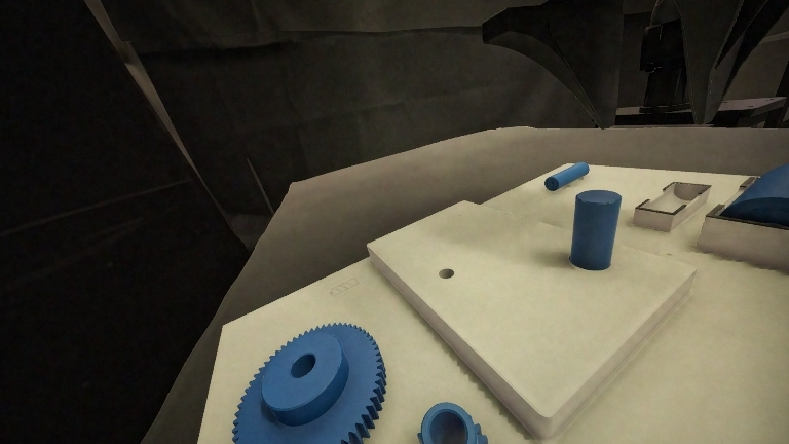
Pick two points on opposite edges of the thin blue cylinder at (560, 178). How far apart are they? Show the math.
Physical size ≈ 5.1 cm
Endpoints: (545, 187), (588, 165)
Size in the image = √((588 - 545)² + (187 - 165)²) = 48 px
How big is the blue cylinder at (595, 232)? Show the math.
Physical size ≈ 3.9 cm
Endpoints: (592, 270), (599, 190)
Size in the image = √((599 - 592)² + (270 - 190)²) = 80 px
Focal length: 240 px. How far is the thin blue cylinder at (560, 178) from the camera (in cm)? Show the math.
Depth = focal length × physical size / size in the image = 240 × 5.1 / 48 = 25.5 cm
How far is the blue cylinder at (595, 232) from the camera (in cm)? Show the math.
Depth = focal length × physical size / size in the image = 240 × 3.9 / 80 = 11.7 cm
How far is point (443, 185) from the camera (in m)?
0.35
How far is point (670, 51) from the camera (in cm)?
34.4
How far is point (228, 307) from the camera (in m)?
0.19
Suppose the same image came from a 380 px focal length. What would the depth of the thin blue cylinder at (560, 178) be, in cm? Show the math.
Depth = focal length × physical size / size in the image = 380 × 5.1 / 48 = 40.4 cm
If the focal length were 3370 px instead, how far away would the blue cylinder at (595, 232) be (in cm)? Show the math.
Depth = focal length × physical size / size in the image = 3370 × 3.9 / 80 = 164.3 cm
